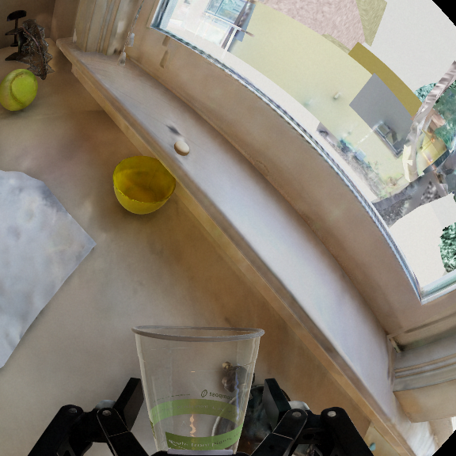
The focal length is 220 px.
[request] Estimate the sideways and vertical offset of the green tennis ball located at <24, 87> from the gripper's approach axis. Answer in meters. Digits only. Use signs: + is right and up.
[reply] -0.241, 0.302
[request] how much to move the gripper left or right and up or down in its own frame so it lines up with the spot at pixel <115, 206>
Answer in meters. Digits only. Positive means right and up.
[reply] -0.090, 0.139
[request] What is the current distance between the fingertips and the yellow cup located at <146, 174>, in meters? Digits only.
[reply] 0.204
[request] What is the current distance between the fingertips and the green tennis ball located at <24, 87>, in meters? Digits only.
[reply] 0.387
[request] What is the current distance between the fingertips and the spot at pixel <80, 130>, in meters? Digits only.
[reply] 0.311
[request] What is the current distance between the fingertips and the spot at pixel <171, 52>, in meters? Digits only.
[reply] 0.337
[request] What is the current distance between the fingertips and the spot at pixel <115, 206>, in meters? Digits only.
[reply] 0.178
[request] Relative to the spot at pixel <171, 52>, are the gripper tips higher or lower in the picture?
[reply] lower
